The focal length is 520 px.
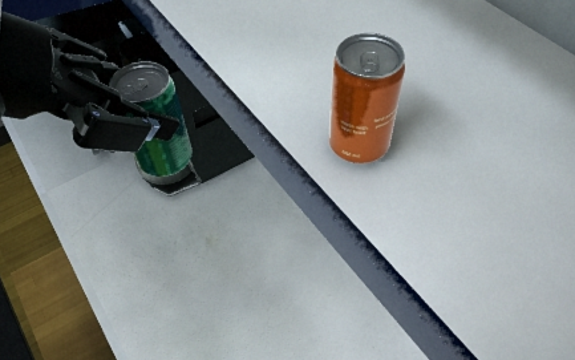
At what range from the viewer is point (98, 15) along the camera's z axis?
1170 millimetres

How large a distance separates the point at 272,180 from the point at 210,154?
0.17 metres

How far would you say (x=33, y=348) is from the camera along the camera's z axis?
1901 millimetres

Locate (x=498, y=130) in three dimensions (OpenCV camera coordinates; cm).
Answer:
(20.1, -4.7, 49.8)

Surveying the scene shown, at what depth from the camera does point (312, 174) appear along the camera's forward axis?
1.544ft

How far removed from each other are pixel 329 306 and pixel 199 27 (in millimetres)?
672

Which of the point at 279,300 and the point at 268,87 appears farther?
the point at 279,300

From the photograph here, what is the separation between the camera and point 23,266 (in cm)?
211.8

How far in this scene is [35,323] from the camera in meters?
1.96

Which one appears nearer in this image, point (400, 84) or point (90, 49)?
point (400, 84)

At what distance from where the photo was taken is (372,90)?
401 millimetres

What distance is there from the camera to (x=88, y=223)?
47.99 inches

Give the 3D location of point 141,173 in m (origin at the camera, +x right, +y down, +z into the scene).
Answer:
(-0.361, -0.016, 1.266)

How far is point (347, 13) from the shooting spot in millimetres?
618

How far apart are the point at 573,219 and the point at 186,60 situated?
45.1 centimetres

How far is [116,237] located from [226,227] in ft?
0.85

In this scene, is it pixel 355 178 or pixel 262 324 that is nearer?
pixel 355 178
